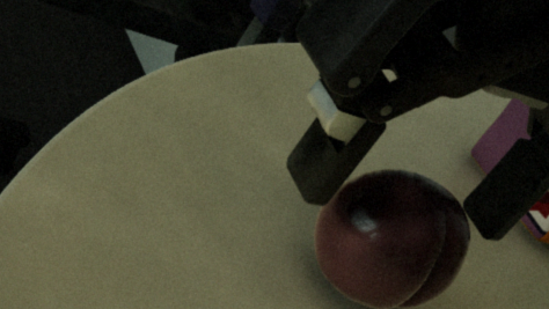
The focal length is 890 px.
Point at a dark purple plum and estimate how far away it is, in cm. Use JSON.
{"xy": [383, 214], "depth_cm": 30.1}
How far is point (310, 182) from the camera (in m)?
0.29
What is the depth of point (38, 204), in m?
0.27
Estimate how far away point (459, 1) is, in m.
0.28
